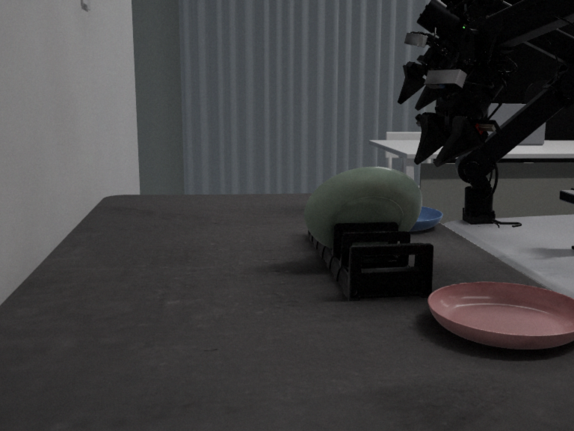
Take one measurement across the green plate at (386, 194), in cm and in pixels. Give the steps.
Actual size ≈ 19.0 cm
Opposite edges: (304, 217), (420, 191)
Size in the image = √((420 − 304)² + (217 − 191)²) = 119 px
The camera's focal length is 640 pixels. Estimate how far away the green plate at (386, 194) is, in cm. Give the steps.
Depth = focal length × actual size ÷ size in the image = 640 × 19.0 ÷ 119 = 102.2 cm
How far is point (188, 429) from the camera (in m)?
0.547
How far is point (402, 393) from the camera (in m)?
0.619
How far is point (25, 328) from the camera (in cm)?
76.9
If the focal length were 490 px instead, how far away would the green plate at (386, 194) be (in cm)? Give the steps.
Depth = focal length × actual size ÷ size in the image = 490 × 19.0 ÷ 119 = 78.2 cm
